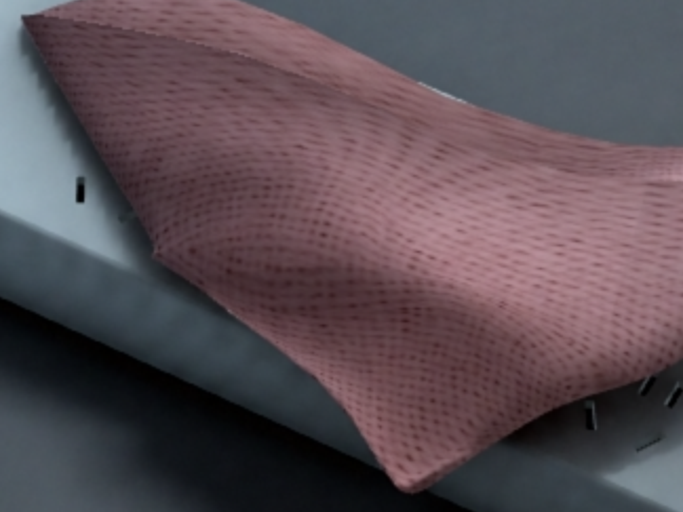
[INFO] depth reading for point column 315, row 24: 86.7 cm
[INFO] camera-to-pink cloth near column 437, row 336 distance: 73.6 cm
[INFO] point column 180, row 97 distance to camera: 77.8 cm
[INFO] point column 154, row 258 camera depth: 76.4 cm
[INFO] depth at point column 412, row 93: 79.1 cm
[INFO] point column 679, row 390 distance from lens: 76.1 cm
